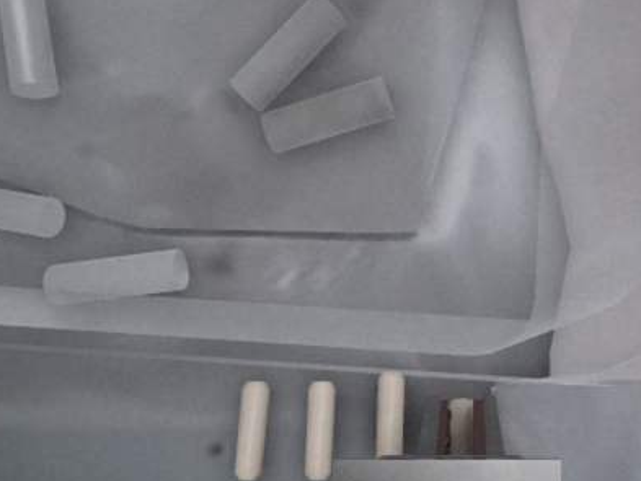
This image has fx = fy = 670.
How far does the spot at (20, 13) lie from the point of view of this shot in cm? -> 26.6 cm
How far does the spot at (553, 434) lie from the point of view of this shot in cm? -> 21.3 cm
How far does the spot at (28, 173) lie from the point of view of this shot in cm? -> 27.7 cm
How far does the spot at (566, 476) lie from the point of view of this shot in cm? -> 20.8 cm
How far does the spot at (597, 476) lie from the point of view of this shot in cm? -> 20.6 cm
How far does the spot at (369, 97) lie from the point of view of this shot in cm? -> 23.4 cm
